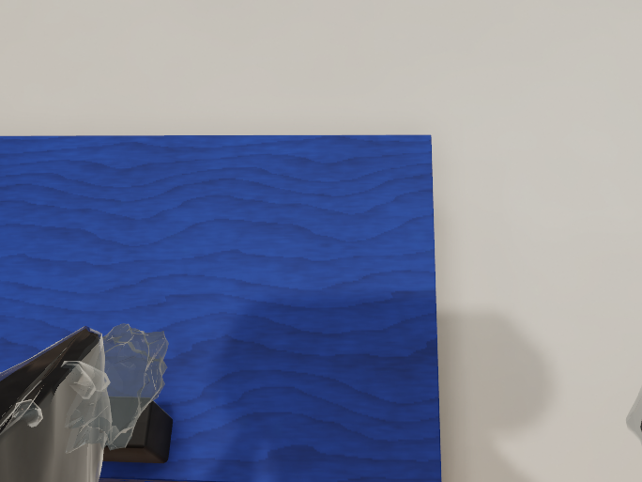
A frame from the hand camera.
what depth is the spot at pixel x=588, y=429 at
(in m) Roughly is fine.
0.22 m, roughly.
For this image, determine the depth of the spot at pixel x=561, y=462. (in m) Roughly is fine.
The camera is 0.22 m from the spot at pixel x=561, y=462.
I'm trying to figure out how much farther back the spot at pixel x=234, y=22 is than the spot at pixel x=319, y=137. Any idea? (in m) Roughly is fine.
It's 0.07 m deeper.
